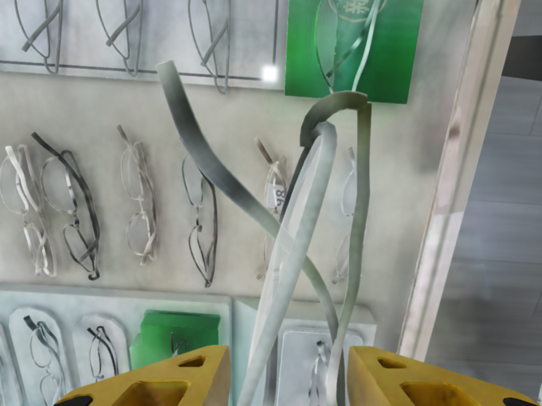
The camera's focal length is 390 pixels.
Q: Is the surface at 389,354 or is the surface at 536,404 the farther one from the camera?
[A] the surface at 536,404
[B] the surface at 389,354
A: B
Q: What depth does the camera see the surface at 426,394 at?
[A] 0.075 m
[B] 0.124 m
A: A
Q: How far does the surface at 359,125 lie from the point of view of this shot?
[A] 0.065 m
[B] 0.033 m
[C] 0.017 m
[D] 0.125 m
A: A
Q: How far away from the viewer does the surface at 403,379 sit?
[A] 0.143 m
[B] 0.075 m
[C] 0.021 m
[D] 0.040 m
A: B
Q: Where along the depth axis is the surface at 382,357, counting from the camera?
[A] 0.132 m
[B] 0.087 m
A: B
